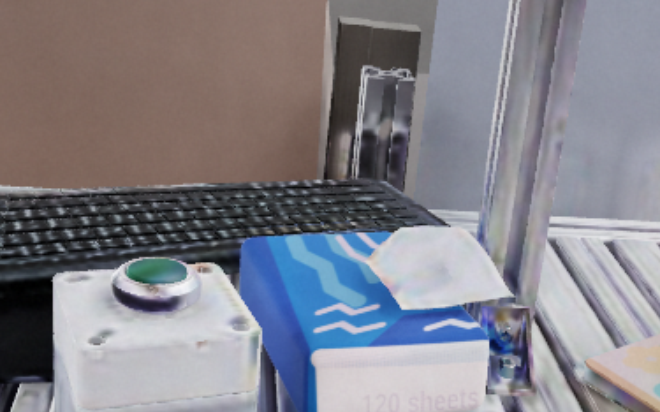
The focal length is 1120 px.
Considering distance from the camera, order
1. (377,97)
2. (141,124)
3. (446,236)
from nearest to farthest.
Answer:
(446,236)
(377,97)
(141,124)

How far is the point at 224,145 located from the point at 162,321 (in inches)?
21.63

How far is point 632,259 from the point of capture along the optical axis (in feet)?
2.423

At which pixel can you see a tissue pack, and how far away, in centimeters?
(410, 331), 52.0 centimeters

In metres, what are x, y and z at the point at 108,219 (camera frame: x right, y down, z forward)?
(-0.128, 0.008, 0.660)

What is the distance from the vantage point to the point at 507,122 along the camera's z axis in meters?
0.541

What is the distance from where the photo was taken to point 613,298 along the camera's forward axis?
2.221ft

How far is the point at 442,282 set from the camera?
0.551 metres

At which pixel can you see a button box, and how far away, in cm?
(120,377), 43.9 cm

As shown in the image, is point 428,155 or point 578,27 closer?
point 578,27

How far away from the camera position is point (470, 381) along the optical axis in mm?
526

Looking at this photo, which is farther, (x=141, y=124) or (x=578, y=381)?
(x=141, y=124)

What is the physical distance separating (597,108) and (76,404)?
660mm

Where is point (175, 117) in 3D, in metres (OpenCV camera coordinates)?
(-0.133, -0.076, 0.985)

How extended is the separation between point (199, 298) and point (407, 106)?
1.565 feet

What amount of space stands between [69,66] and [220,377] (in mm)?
568

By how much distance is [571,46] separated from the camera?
528 millimetres

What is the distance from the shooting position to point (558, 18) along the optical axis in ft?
1.740

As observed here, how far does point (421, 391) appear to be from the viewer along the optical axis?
0.518 meters
